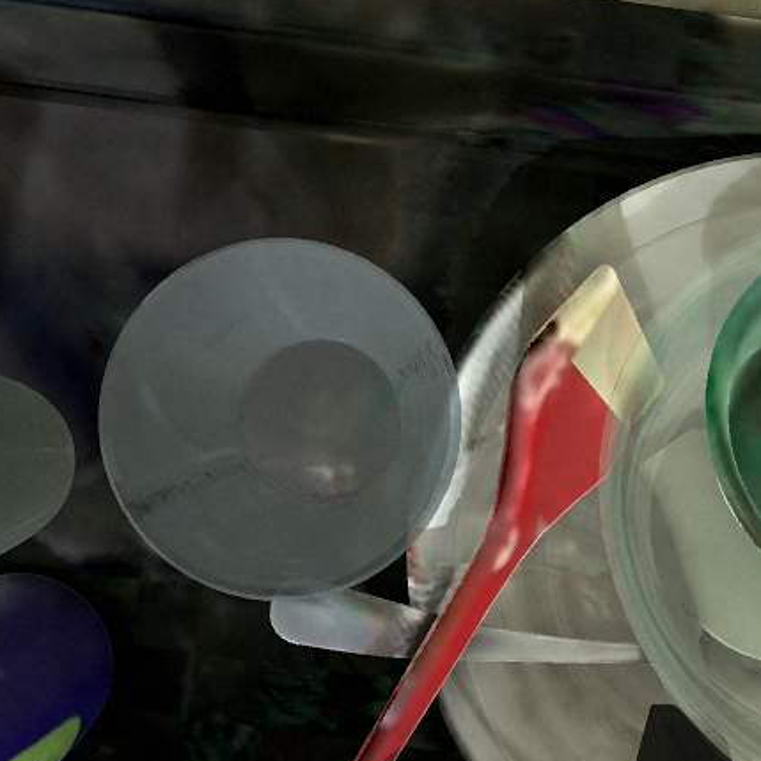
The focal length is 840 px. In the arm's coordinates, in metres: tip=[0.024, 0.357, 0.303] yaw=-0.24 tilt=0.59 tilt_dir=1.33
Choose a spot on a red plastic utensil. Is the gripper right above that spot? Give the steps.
Red plastic utensil: pixel (563, 451)
Where the gripper would land: (351, 526)
Gap right in the picture ~ 0.067 m
Gap up in the picture ~ 0.032 m
Picture right, in the arm's axes = (cos(yaw), sin(yaw)) = (cos(-0.24), sin(-0.24)) = (0.971, -0.238)
Picture up, in the arm's axes = (-sin(yaw), cos(yaw)) = (0.238, 0.971)
Move = gap right * picture right + gap up * picture up = 0.067 * (0.971, -0.238) + 0.032 * (0.238, 0.971) = (0.073, 0.015) m
Target = tip + move = (0.024, 0.357) + (0.073, 0.015) = (0.097, 0.372) m
Distance to move = sqrt(0.073**2 + 0.015**2) = 0.075 m
Lined up (within 0.02 m)? 0.075 >= 0.02, so no
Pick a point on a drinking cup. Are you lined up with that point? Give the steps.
Drinking cup: pixel (291, 382)
Where the gripper would land: (351, 526)
Gap right in the picture ~ -0.023 m
Gap up in the picture ~ 0.055 m
Picture right, in the arm's axes = (cos(yaw), sin(yaw)) = (cos(-0.24), sin(-0.24)) = (0.971, -0.238)
Picture up, in the arm's axes = (-sin(yaw), cos(yaw)) = (0.238, 0.971)
Move = gap right * picture right + gap up * picture up = -0.023 * (0.971, -0.238) + 0.055 * (0.238, 0.971) = (-0.009, 0.059) m
Target = tip + move = (0.024, 0.357) + (-0.009, 0.059) = (0.015, 0.416) m
Distance to move = sqrt((-0.009)**2 + 0.059**2) = 0.060 m
Lined up (within 0.02 m)? 0.060 >= 0.02, so no
